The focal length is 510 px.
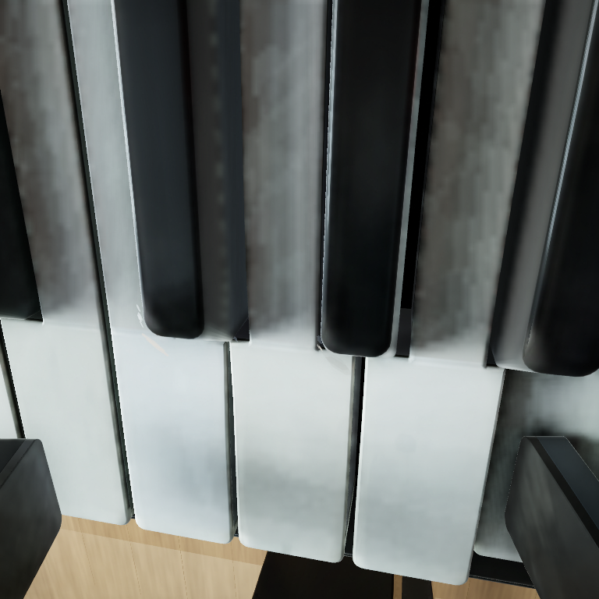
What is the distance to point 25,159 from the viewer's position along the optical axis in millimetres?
85

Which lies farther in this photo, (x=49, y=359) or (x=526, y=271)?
(x=49, y=359)

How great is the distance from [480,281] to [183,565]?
142.8 cm

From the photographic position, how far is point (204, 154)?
2.75 inches

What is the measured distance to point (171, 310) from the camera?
0.247ft

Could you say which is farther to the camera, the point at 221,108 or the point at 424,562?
the point at 424,562

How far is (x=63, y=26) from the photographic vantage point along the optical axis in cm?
7.7

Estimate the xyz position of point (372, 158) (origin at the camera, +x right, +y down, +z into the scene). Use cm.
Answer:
(0.9, -1.7, 6.2)

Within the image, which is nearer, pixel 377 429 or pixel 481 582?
pixel 377 429

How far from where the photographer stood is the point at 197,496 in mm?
104

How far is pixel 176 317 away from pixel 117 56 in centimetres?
3.6

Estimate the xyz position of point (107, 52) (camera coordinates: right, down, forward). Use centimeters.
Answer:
(-2.9, -3.7, 7.6)

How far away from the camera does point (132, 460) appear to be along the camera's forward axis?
0.342ft

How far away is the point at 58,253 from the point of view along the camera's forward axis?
9.0 cm

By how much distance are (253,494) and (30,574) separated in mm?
40

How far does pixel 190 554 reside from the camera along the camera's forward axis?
1.268 meters
